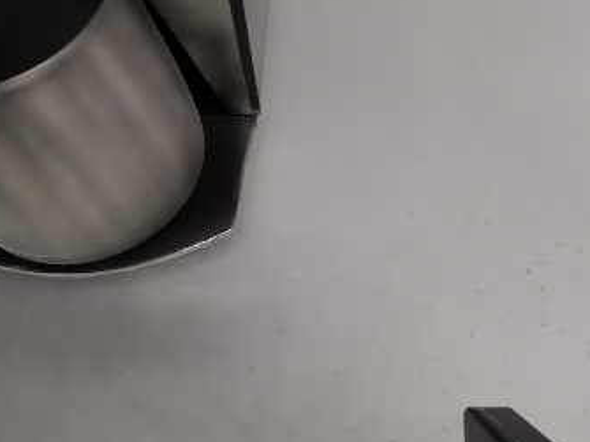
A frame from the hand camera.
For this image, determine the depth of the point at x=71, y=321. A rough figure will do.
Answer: 0.27 m.
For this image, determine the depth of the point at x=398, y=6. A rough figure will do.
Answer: 0.38 m.
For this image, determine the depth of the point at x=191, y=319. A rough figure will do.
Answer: 0.27 m.
